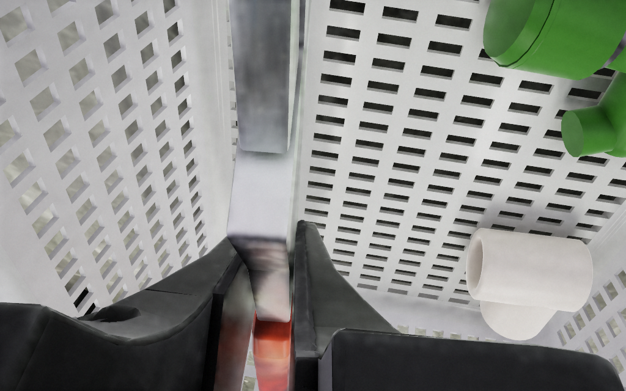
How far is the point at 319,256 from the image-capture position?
116 mm

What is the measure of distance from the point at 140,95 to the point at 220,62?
0.042 m

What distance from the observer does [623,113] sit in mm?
167

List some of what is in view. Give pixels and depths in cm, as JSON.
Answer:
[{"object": "white plastic basket", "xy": [602, 235], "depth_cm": 24.2}, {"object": "white pipe fitting", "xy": [523, 290], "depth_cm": 22.7}]

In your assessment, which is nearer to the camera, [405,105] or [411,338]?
[411,338]

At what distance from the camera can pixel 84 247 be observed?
16.3cm

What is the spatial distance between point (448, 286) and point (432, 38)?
0.159 metres

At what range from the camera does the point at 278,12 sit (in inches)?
2.44

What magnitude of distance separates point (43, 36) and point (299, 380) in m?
0.107

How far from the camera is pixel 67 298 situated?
0.535ft

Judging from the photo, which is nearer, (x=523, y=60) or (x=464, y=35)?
(x=523, y=60)

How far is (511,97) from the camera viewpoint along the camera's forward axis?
0.191m

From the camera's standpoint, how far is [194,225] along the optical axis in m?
0.242

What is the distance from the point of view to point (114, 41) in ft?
0.662

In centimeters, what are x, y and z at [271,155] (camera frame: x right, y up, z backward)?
(-0.7, 0.7, -8.4)

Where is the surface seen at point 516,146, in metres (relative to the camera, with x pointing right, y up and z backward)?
(0.086, 0.020, -0.215)

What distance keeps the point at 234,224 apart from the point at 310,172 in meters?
0.156

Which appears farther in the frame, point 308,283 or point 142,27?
point 142,27
